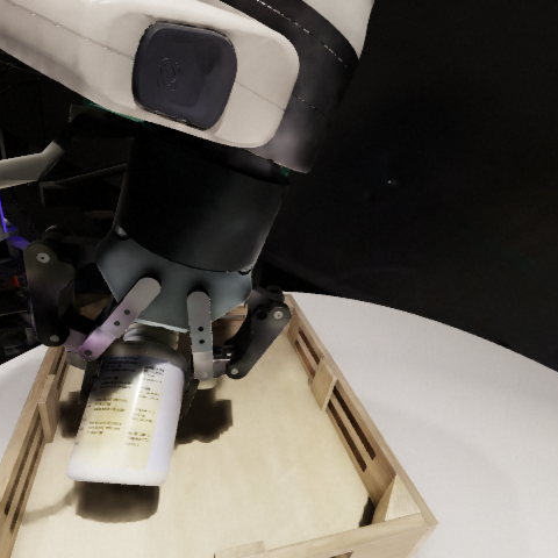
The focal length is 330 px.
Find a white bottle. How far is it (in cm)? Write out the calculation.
Position in the image: (126, 401)
Opposite edges: (88, 397), (179, 414)
Size in the image = √((179 - 88)² + (414 - 397)²) = 93 px
Physical size ≈ 5.3 cm
Distance = focal length · physical size / size in the image = 330 · 5.3 / 93 = 18.8 cm
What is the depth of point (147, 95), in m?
0.081
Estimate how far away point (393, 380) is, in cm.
42.6
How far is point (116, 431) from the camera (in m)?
0.177
